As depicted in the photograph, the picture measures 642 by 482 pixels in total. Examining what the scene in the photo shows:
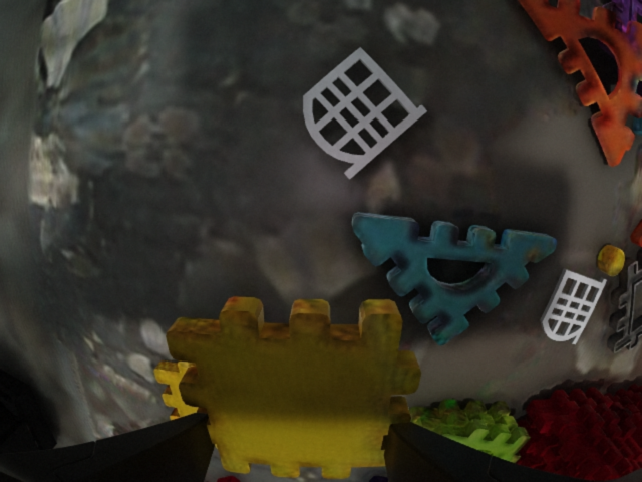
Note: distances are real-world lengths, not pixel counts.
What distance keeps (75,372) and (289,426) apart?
0.462ft

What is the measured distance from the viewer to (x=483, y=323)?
0.376 feet

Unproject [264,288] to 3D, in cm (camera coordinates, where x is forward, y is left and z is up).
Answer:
(11.3, 2.0, -1.7)

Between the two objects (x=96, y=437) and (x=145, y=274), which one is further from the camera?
(x=96, y=437)

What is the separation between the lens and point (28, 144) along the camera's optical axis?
101mm

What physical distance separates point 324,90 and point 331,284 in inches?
2.50

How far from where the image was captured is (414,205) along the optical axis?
0.104 metres

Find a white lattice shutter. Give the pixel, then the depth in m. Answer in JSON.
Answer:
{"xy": [570, 296], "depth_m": 0.108}

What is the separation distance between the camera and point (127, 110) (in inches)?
3.83

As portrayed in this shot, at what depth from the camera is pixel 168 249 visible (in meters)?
0.111

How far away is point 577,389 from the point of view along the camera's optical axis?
0.405 feet

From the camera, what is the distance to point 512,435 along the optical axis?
0.374 ft

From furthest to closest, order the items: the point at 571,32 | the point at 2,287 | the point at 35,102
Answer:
the point at 2,287, the point at 35,102, the point at 571,32

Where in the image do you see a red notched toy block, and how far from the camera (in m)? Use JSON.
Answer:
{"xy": [598, 451], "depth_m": 0.086}

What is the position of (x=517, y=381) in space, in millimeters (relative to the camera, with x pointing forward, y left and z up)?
(123, -89, -63)

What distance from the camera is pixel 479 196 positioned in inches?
4.00

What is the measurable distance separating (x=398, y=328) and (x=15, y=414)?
0.761 ft

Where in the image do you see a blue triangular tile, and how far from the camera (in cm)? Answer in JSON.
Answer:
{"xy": [407, 246], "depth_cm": 10.0}

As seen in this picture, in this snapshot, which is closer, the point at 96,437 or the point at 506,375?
the point at 506,375
